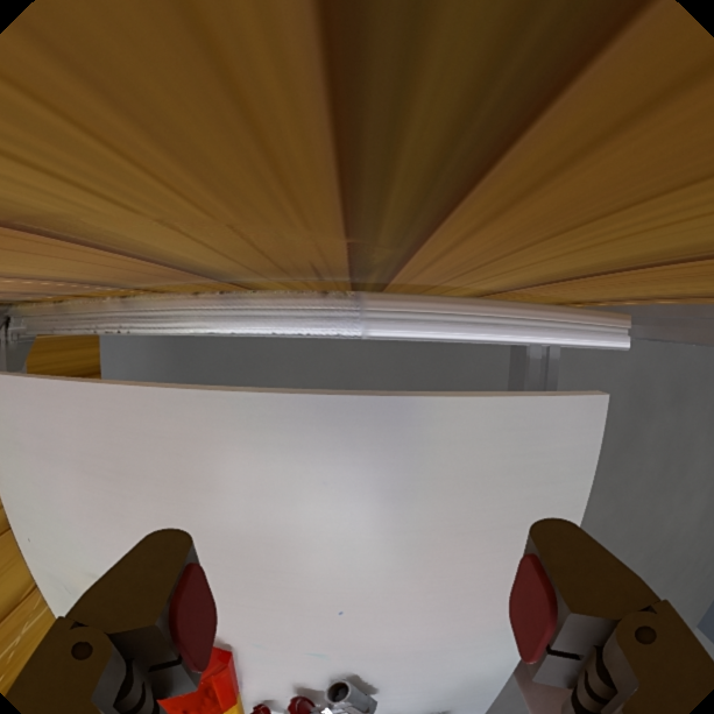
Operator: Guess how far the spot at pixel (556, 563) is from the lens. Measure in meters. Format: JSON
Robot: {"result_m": 0.069}
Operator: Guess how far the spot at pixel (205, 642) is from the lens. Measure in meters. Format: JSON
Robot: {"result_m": 0.067}
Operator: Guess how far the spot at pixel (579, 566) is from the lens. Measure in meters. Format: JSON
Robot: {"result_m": 0.065}
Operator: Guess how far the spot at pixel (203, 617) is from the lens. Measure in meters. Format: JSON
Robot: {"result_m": 0.071}
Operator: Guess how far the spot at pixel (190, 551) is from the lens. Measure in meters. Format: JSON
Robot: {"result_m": 0.081}
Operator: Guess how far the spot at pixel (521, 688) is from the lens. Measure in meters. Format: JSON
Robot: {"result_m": 0.281}
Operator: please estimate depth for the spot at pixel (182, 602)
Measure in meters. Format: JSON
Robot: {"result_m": 0.062}
